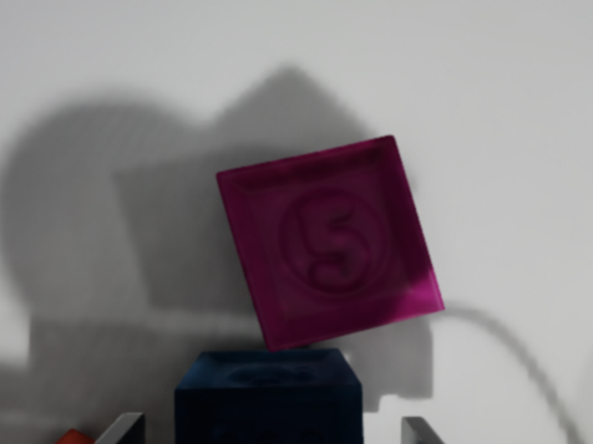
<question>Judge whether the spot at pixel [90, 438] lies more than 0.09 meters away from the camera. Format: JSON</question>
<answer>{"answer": true}</answer>
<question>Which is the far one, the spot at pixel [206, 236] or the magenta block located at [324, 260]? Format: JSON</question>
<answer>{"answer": "spot at pixel [206, 236]"}</answer>
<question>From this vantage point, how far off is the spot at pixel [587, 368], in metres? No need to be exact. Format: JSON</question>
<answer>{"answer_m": 0.20}</answer>
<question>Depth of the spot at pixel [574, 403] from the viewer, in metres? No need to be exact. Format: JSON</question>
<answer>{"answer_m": 0.20}</answer>
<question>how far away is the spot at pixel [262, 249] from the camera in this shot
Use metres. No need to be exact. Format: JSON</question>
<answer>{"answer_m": 0.15}</answer>
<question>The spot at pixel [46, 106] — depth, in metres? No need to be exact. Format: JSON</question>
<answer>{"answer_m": 0.19}</answer>
